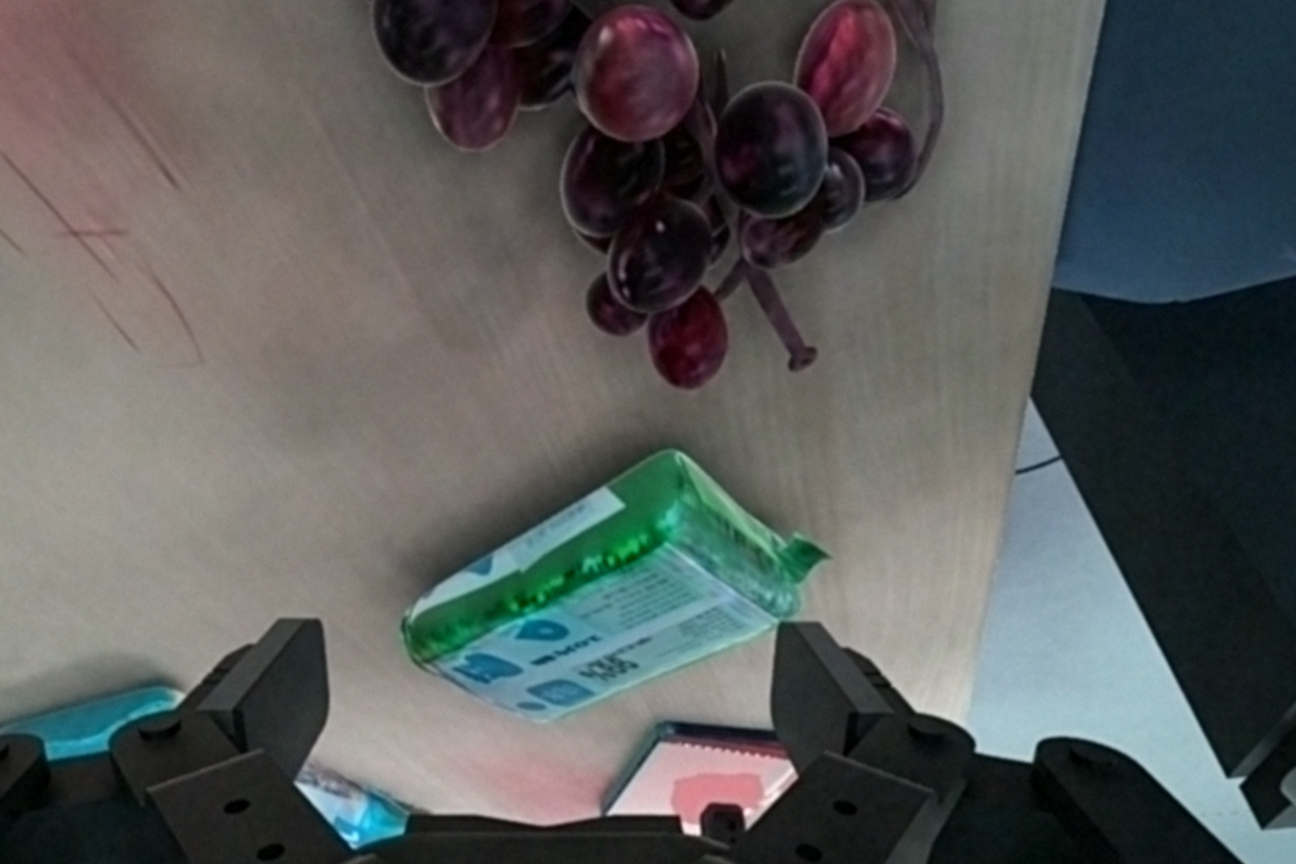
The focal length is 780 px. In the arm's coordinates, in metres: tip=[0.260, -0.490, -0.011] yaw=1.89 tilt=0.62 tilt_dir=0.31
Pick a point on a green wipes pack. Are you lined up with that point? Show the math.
Green wipes pack: at (664, 547)
Going straight down, the gripper lands at: (557, 365)
Error right in the image ≈ 0.029 m
Error up in the image ≈ -0.033 m
Image right, in the arm's axes = (cos(yaw), sin(yaw)) = (cos(1.89), sin(1.89)) = (-0.314, 0.949)
Image up, in the arm's axes = (-sin(yaw), cos(yaw)) = (-0.949, -0.314)
Move = error right × image right + error up × image up = 0.029 × (-0.314, 0.949) + (-0.033) × (-0.949, -0.314) = (0.022, 0.038) m
Target = tip + move = (0.260, -0.490) + (0.022, 0.038) = (0.282, -0.452) m
Length of the move = √(0.022² + 0.038²) = 0.044 m
Lined up (within 0.02 m)? 0.044 ≥ 0.02, so no
